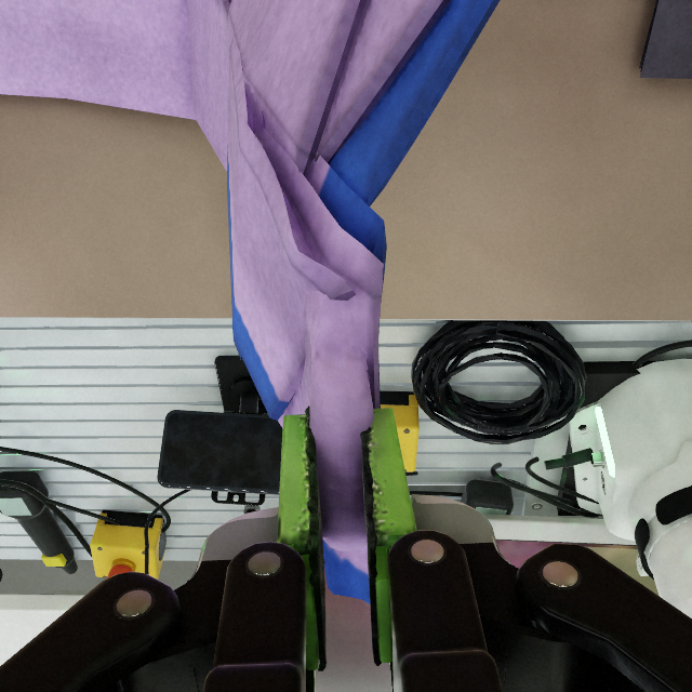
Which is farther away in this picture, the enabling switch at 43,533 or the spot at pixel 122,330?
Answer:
The enabling switch at 43,533
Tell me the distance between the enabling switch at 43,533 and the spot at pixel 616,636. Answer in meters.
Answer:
0.935m
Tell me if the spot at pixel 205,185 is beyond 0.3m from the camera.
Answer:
Yes
